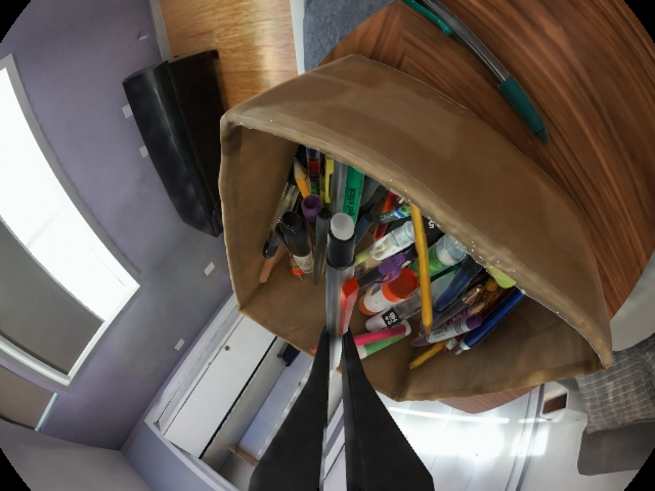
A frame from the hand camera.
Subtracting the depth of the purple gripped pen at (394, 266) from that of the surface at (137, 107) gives 92 cm.
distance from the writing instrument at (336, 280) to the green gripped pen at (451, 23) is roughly 14 cm
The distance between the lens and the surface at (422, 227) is 15 cm.
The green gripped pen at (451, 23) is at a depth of 9 cm.
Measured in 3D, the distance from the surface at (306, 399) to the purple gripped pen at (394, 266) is 11 cm.
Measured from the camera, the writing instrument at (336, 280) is 7 cm away.
